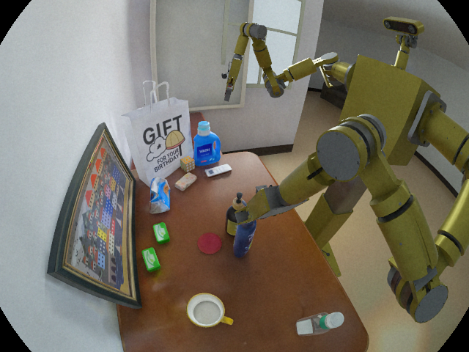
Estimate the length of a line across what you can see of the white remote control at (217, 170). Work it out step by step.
Real size: about 13.9 cm
Edges: (205, 174), (230, 167)
Apparent size = sqrt((230 - 205)^2 + (174 - 167)^2) = 26 px
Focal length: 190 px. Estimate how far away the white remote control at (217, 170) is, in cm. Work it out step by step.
Depth = focal length * real size / apparent size = 190 * 13.9 / 26 = 101.6 cm
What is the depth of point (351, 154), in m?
0.166
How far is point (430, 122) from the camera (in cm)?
27.4
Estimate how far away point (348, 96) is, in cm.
57.9
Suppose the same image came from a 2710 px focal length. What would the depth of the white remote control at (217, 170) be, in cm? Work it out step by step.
Depth = focal length * real size / apparent size = 2710 * 13.9 / 26 = 1448.8 cm
